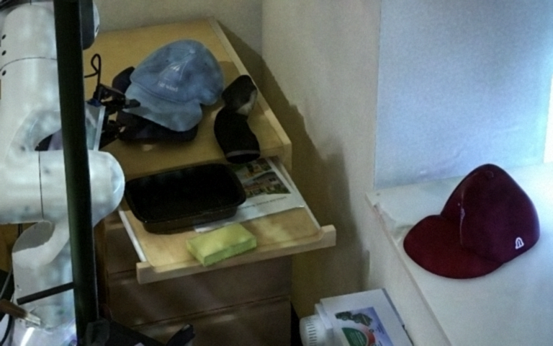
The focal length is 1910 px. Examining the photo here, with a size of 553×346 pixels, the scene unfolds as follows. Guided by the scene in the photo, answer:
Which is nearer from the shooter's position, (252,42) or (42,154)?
(42,154)

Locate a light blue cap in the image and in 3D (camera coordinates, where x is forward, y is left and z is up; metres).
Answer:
(188, 73), at (3.854, 0.178, 0.201)

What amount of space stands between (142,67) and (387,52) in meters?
0.66

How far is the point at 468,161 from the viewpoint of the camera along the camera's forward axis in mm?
3635

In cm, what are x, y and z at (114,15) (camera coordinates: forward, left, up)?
(415.8, 35.3, 34.2)

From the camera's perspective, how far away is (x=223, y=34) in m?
4.16

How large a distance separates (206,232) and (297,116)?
54.8 centimetres

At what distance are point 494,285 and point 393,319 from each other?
0.26m

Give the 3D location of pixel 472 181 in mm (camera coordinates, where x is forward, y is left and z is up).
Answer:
(3427, -351, -15)

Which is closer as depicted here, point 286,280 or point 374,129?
point 374,129

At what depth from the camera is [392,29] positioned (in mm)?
3422

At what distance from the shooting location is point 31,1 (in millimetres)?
3112

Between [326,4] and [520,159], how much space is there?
1.583 feet

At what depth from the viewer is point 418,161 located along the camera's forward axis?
141.80 inches

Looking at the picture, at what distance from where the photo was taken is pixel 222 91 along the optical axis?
3.92m

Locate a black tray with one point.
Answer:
(177,209)

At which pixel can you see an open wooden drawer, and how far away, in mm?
(294, 225), 3651 mm

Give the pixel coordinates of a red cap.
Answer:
(488, 215)

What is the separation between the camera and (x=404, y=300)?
138.67 inches

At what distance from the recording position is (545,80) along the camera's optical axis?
358.0 centimetres
